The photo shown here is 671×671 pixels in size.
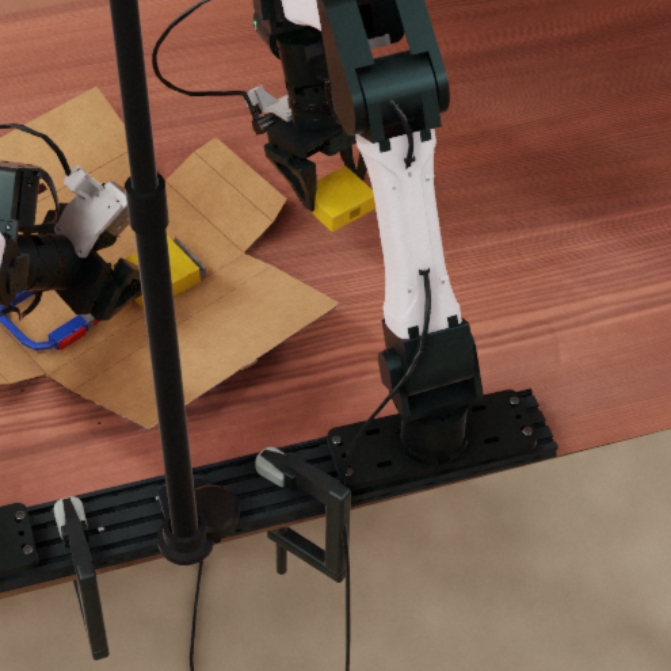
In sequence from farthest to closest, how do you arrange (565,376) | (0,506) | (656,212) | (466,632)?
(466,632), (656,212), (565,376), (0,506)

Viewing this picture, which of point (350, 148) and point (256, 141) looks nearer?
point (350, 148)

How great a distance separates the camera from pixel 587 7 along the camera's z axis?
2172 mm

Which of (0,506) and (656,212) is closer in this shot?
(0,506)

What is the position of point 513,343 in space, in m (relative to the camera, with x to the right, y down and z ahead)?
(0.189, 0.008, 1.827)

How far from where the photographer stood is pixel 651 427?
1.761 m

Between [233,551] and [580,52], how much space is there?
937 mm

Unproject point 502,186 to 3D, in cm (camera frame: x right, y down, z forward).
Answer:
(19.2, -17.2, 197.1)

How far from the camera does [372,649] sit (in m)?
2.485

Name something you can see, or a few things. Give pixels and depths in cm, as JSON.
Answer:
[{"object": "yellow block", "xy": [346, 191], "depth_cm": 185.1}]

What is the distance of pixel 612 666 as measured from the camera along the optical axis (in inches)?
97.42

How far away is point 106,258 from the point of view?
1.890m

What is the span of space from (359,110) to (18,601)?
1.281 metres

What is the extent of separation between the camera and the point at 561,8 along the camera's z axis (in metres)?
2.170

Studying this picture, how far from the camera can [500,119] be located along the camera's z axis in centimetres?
204.0

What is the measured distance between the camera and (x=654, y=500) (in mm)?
2650

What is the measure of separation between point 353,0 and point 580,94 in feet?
2.100

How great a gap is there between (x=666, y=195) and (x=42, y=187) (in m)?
0.716
